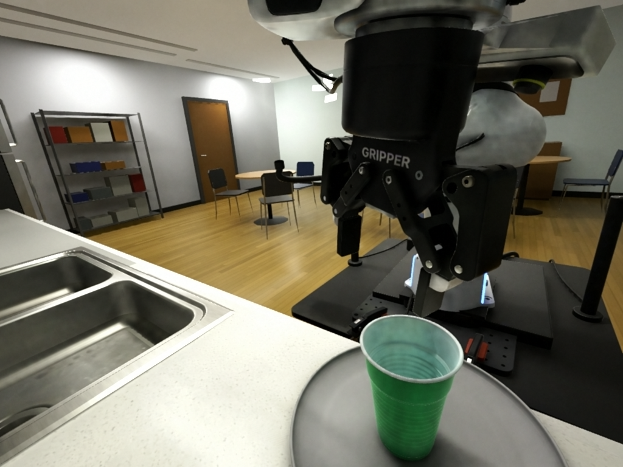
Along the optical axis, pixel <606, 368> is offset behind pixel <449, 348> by 20 cm.
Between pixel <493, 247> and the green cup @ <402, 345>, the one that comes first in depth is pixel <493, 247>.
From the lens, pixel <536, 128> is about 45 cm away.
